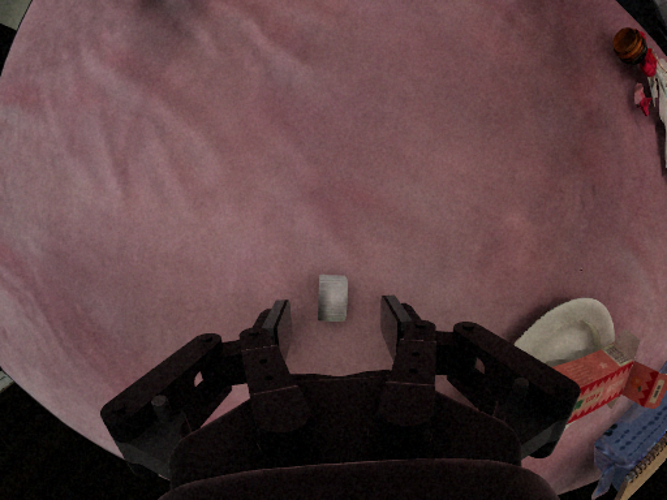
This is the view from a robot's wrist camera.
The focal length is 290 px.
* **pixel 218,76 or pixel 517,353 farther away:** pixel 218,76
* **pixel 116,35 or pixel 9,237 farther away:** pixel 9,237
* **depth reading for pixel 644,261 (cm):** 19.6
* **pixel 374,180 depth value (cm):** 18.1
